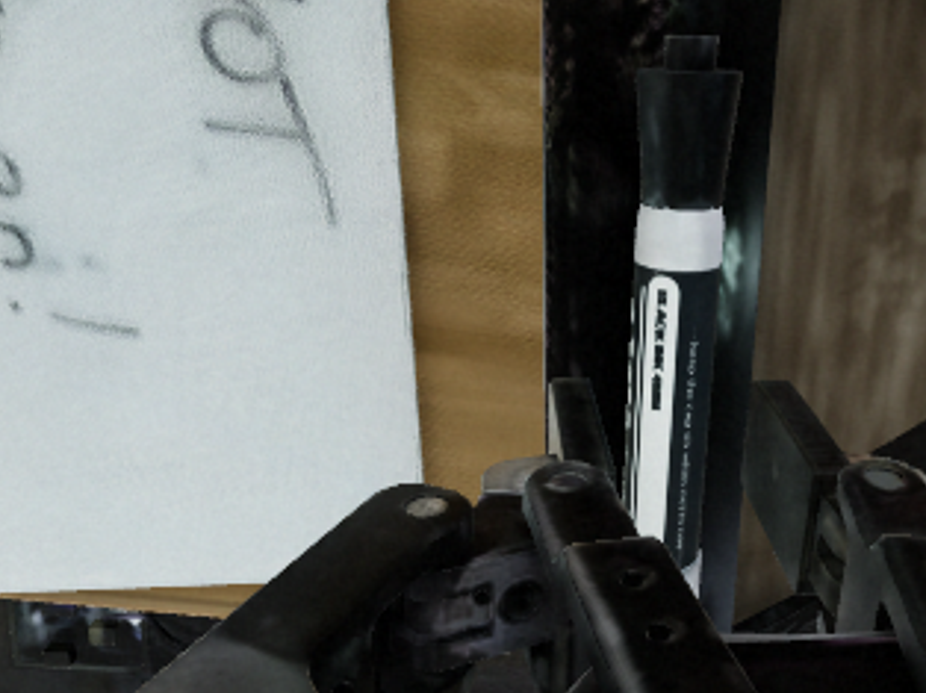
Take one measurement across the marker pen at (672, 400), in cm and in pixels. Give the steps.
Actual span ≈ 1.6 cm
Endpoints: (628, 398), (710, 402)
Span in pixels = √((710 - 628)² + (402 - 398)²) = 82 px
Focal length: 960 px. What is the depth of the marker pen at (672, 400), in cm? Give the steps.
Depth = focal length × actual span / span in pixels = 960 × 1.6 / 82 = 18.7 cm
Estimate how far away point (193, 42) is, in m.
0.351
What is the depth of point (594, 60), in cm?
17.3
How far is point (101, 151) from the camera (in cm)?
36.3
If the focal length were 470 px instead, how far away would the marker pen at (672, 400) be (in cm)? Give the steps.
Depth = focal length × actual span / span in pixels = 470 × 1.6 / 82 = 9.2 cm
